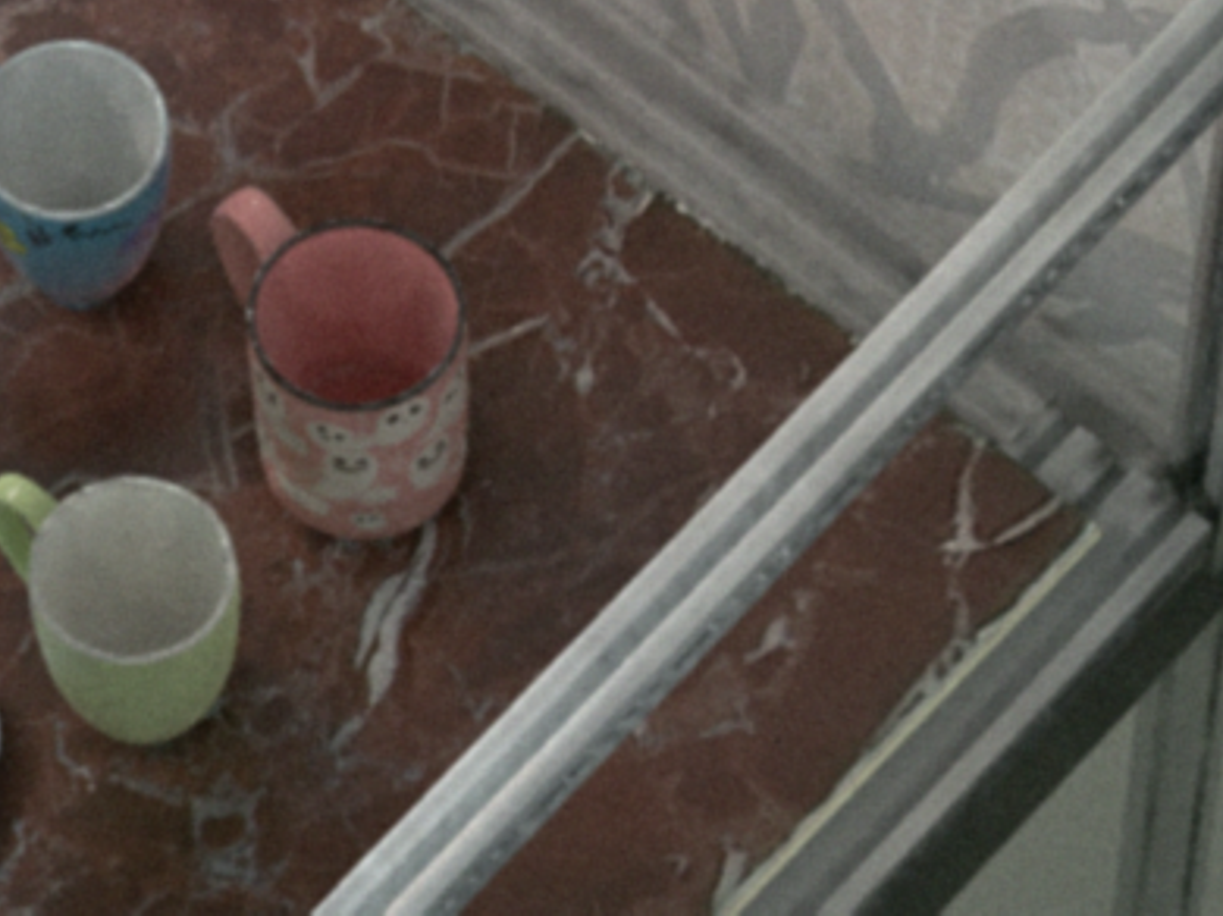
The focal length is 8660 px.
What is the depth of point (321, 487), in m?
3.495
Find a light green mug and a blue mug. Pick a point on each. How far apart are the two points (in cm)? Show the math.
Light green mug: at (101, 635), depth ≈ 350.1 cm
Blue mug: at (89, 177), depth ≈ 360.1 cm
Gap across the image ≈ 18.3 cm
Depth gap = 360.1 − 350.1 = 10.0 cm
Total distance = √(gap across the image² + depth gap²) = √(18.3² + 10.0²) = 20.9 cm
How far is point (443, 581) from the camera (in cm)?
352.4
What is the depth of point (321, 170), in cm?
362.0
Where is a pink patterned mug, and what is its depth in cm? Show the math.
Location: (387, 409)
Edges: (251, 376), (467, 329)
Size in pixels = √((467 − 251)² + (376 − 329)²) = 221 px
Actual size ≈ 8.9 cm
Depth = focal length × actual size / size in pixels = 8660 × 8.9 / 221 = 348.8 cm
